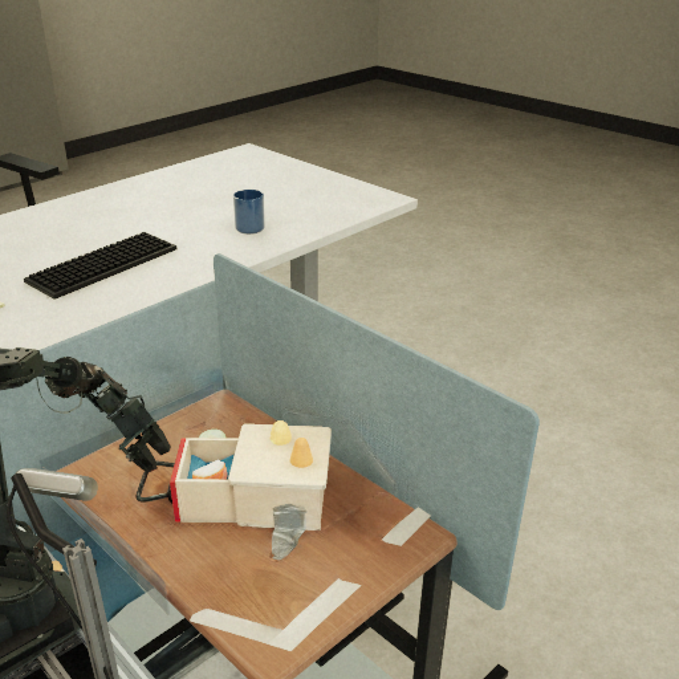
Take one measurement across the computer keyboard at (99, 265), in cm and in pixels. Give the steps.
Real size ≈ 35.2 cm
Edge pixels: (36, 289), (165, 240)
Size in the image = sqrt((165 - 36)^2 + (289 - 240)^2) = 138 px
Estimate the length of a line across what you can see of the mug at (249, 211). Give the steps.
Real size ≈ 12.4 cm
Edge pixels: (249, 189), (249, 234)
Size in the image = 234 - 189 = 45 px
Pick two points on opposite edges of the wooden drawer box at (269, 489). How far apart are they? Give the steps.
Real size ≈ 13.9 cm
Edge pixels: (233, 486), (323, 495)
Size in the image = sqrt((323 - 233)^2 + (495 - 486)^2) = 90 px
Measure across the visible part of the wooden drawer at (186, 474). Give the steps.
Real size ≈ 13.9 cm
Edge pixels: (186, 437), (186, 522)
Size in the image = 522 - 437 = 85 px
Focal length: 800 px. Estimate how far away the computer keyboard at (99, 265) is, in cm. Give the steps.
Depth = focal length * real size / size in the image = 800 * 35.2 / 138 = 204.1 cm
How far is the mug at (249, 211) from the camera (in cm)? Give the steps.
Depth = focal length * real size / size in the image = 800 * 12.4 / 45 = 220.4 cm
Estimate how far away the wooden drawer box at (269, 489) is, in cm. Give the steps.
Depth = focal length * real size / size in the image = 800 * 13.9 / 90 = 123.6 cm
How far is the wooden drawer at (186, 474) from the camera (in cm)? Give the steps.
Depth = focal length * real size / size in the image = 800 * 13.9 / 85 = 130.8 cm
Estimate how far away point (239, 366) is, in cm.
155.9
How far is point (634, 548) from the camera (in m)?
2.125
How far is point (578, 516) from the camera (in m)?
2.228
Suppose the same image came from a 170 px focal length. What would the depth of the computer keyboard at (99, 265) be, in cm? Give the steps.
Depth = focal length * real size / size in the image = 170 * 35.2 / 138 = 43.4 cm
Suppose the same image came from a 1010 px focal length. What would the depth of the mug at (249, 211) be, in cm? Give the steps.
Depth = focal length * real size / size in the image = 1010 * 12.4 / 45 = 278.3 cm
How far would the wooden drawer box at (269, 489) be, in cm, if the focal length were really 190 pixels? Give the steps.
Depth = focal length * real size / size in the image = 190 * 13.9 / 90 = 29.3 cm
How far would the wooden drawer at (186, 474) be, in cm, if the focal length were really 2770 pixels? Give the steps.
Depth = focal length * real size / size in the image = 2770 * 13.9 / 85 = 453.0 cm
